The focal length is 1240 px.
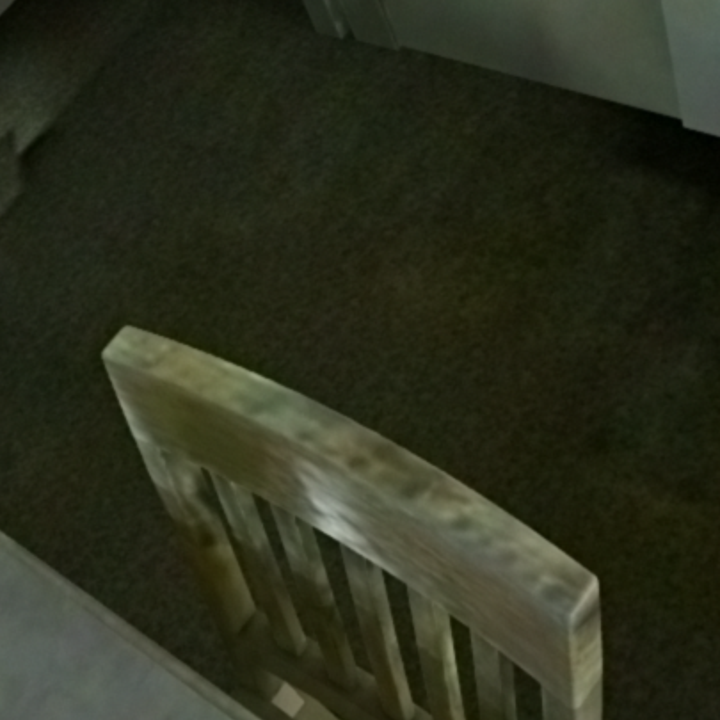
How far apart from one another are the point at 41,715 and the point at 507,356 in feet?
3.672

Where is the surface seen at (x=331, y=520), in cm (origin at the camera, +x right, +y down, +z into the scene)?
(-2.0, 11.1, 86.4)

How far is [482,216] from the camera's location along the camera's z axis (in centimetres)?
208.0

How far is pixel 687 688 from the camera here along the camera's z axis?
1.550m

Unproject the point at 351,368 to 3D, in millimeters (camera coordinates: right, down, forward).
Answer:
(-15, 14, 1986)

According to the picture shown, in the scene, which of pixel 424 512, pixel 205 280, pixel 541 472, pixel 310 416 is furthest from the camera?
pixel 205 280

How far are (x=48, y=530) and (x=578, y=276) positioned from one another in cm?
93.6

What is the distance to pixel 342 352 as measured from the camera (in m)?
2.010

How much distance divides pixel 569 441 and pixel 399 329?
1.160 ft

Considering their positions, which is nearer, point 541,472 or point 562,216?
point 541,472

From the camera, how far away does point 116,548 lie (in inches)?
76.01

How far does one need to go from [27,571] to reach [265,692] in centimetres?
32.2

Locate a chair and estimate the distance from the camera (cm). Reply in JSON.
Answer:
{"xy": [436, 523], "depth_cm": 76.1}

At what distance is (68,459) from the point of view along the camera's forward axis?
81.31 inches

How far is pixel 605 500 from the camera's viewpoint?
1.723 meters

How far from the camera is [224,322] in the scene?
2128 mm

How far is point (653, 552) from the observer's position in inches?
65.40

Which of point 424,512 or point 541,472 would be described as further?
point 541,472
